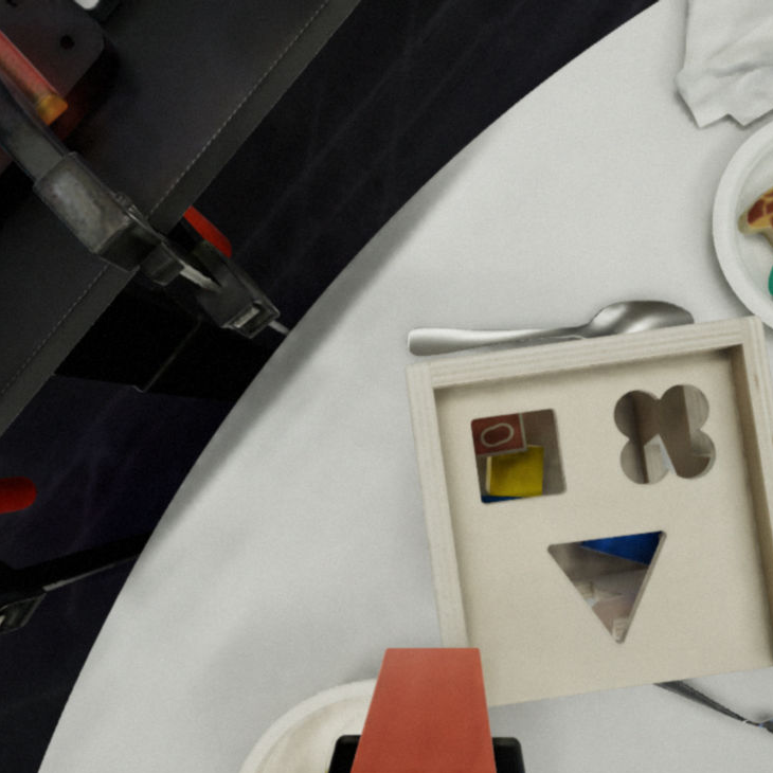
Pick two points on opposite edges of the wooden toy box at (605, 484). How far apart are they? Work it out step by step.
True size ≈ 13.9 cm
Opposite edges: (585, 338), (633, 685)
Apparent size = √((633 − 585)² + (685 − 338)²) = 350 px
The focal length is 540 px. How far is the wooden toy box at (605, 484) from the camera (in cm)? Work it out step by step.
Depth = focal length × true size / apparent size = 540 × 13.9 / 350 = 21.4 cm
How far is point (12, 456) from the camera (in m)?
1.089
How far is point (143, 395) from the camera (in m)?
1.096
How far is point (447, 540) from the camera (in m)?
0.205
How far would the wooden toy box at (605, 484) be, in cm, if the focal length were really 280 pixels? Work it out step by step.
Depth = focal length × true size / apparent size = 280 × 13.9 / 350 = 11.1 cm
